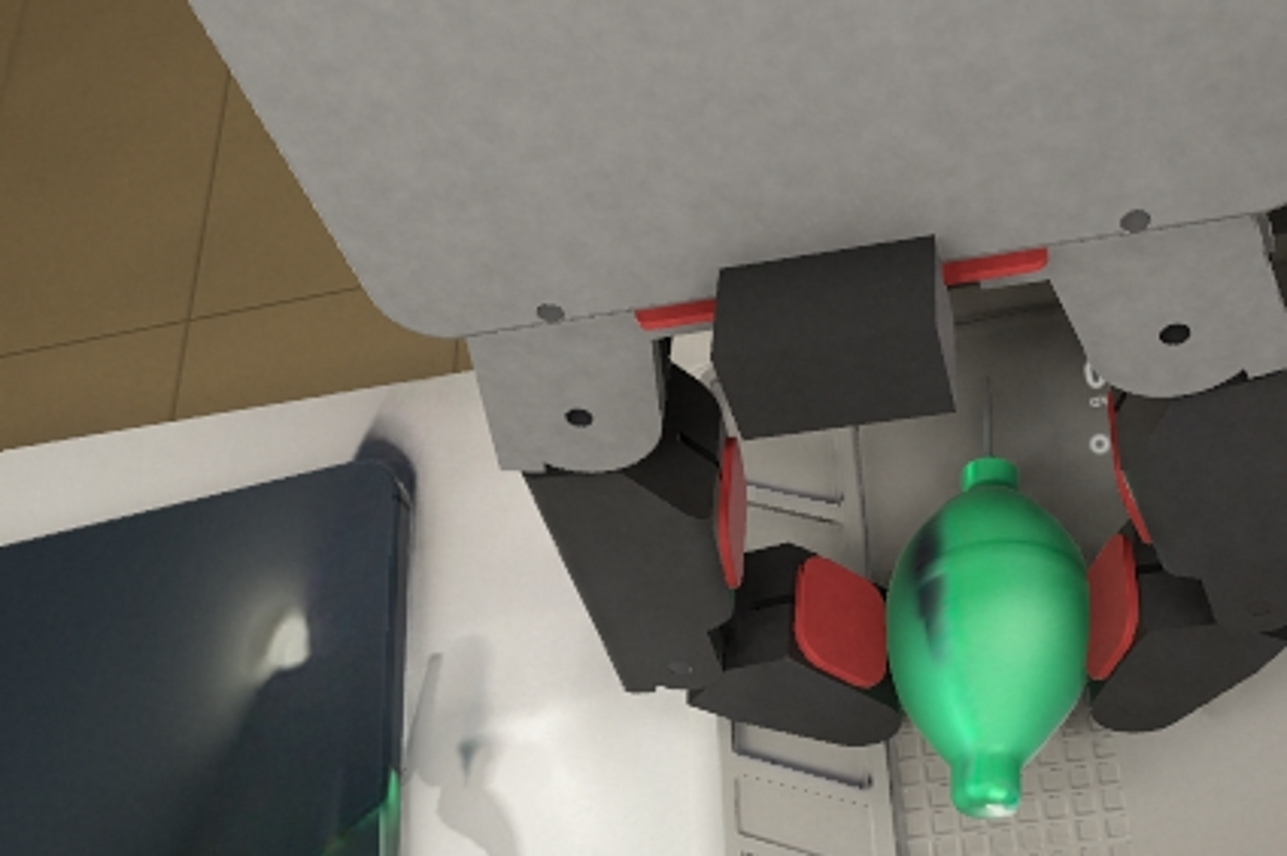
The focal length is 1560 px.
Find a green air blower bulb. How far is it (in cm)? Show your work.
Position in the image: (997, 605)
Edges: (886, 597), (1089, 597)
Size in pixels = 1089 − 886 = 203 px
Real size ≈ 5.4 cm
Depth = focal length × real size / size in pixels = 1560 × 5.4 / 203 = 41.5 cm
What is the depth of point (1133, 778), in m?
0.443
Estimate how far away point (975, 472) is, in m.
0.449
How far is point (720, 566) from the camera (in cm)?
36.7
